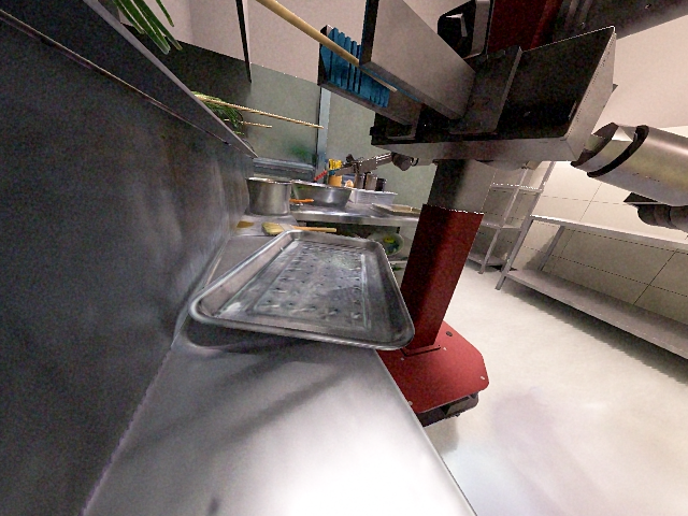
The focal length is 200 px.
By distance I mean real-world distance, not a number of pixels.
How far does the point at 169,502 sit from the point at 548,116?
0.255 meters

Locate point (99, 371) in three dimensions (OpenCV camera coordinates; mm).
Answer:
(-108, 50, 89)

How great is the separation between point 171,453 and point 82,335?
0.234 feet

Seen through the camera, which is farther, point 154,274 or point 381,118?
point 381,118

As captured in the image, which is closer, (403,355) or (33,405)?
(33,405)

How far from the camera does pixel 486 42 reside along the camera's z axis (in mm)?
128

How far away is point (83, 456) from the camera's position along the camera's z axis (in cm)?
8.0

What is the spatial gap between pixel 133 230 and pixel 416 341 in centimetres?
81.5

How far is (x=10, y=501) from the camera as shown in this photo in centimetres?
5.8

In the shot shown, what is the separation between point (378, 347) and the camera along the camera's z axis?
0.154 m

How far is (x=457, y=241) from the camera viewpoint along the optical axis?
24.21 inches

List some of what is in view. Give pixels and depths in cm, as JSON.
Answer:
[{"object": "steel tray", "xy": [290, 284], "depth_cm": 25.7}, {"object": "green onion skewer", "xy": [133, 13], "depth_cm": 11.3}, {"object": "steel pot", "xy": [273, 196], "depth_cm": 58.5}]

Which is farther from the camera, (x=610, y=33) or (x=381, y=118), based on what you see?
(x=381, y=118)

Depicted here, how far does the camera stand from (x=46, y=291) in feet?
0.227

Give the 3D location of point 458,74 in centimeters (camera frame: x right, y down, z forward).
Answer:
(6.3, -10.0, 11.0)

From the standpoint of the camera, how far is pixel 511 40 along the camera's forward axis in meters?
0.414

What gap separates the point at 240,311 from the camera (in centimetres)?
19.9

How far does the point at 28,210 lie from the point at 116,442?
10.9 centimetres
